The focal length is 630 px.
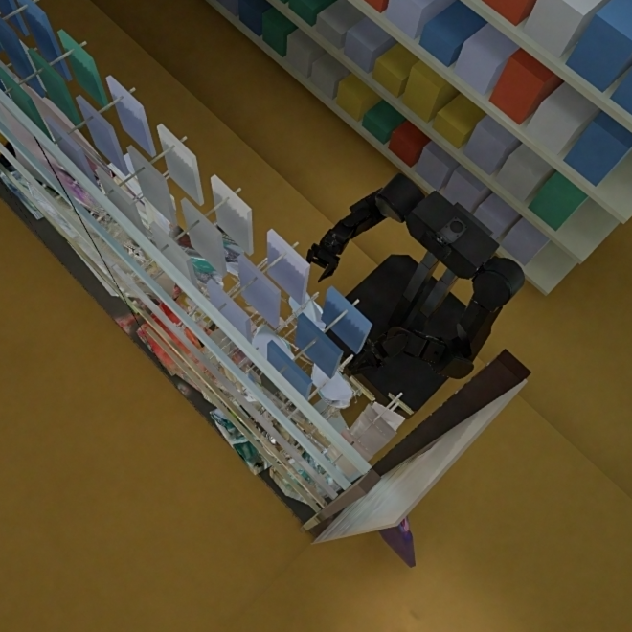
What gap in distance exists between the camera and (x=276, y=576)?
2772 millimetres

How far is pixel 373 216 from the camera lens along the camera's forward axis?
222.3 centimetres

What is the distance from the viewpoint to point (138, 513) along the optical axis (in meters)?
2.82

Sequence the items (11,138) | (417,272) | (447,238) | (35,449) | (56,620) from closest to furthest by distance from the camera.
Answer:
(11,138)
(447,238)
(417,272)
(56,620)
(35,449)

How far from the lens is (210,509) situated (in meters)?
2.85

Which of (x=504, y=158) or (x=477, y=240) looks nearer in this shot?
(x=477, y=240)

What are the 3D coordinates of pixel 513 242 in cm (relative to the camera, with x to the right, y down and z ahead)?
(99.8, -37.0, 319.2)

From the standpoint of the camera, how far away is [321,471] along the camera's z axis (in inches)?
102.50

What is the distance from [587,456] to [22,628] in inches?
103.45

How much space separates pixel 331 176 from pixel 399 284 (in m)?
0.84

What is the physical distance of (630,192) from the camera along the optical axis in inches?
100.41

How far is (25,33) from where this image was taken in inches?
63.83

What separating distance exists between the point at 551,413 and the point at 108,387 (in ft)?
7.04

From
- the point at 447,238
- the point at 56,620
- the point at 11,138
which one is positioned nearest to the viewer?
the point at 11,138

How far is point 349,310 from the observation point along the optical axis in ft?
3.99

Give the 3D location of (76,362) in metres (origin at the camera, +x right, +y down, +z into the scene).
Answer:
(-1.149, 0.222, 3.039)

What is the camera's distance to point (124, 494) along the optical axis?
284.6 centimetres

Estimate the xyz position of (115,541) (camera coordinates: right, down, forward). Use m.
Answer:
(-0.874, 0.983, 2.776)

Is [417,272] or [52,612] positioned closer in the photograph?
[417,272]

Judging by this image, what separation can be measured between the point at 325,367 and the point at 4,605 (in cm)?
218.6

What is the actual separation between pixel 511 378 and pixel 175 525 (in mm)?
2147

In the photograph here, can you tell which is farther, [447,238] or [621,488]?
[621,488]

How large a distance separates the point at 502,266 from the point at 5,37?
55.60 inches
